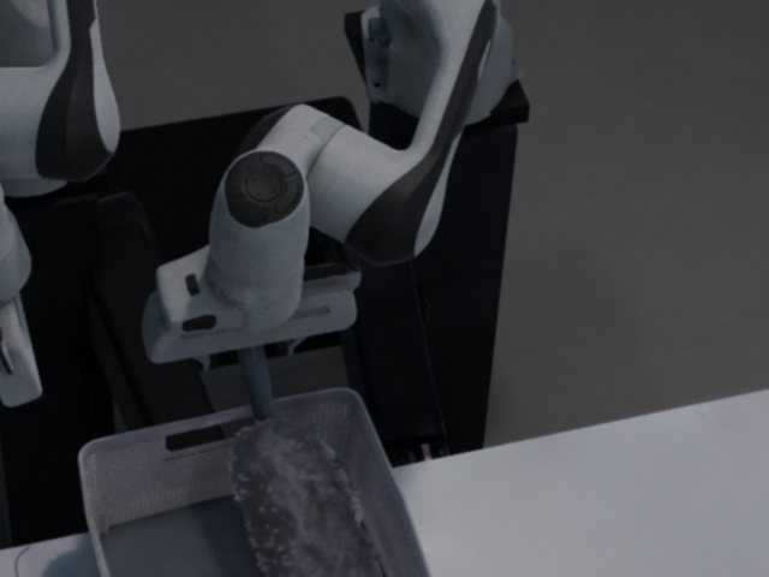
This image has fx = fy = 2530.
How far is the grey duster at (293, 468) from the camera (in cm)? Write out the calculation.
Physical size ≈ 10.5 cm
Edge pixels: (231, 490), (337, 453)
Size in the image = √((337 − 231)² + (490 − 453)²) = 112 px
Depth = focal length × physical size / size in the image = 2530 × 10.5 / 112 = 237.2 cm
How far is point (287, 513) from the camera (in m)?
2.318
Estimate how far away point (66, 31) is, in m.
2.167
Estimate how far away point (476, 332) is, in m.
3.214
